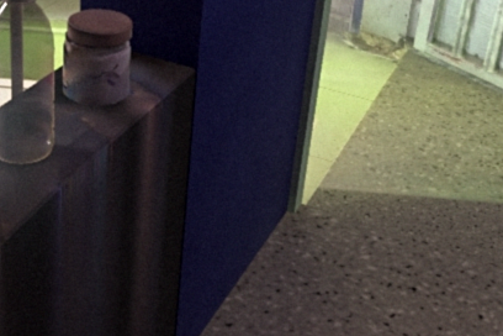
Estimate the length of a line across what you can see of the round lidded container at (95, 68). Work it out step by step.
Actual size ≈ 7.2 cm
Endpoints: (62, 67), (129, 70)
Size in pixels = sqrt((129 - 62)^2 + (70 - 67)^2) = 67 px
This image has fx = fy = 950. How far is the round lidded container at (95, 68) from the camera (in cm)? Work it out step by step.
Distance from the camera = focal length * actual size / size in pixels = 950 * 7.2 / 67 = 102.1 cm
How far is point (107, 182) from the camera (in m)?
1.034
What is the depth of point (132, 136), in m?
1.065
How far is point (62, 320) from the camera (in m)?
1.012
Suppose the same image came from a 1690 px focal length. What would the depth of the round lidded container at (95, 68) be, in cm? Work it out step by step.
Distance from the camera = focal length * actual size / size in pixels = 1690 * 7.2 / 67 = 181.6 cm
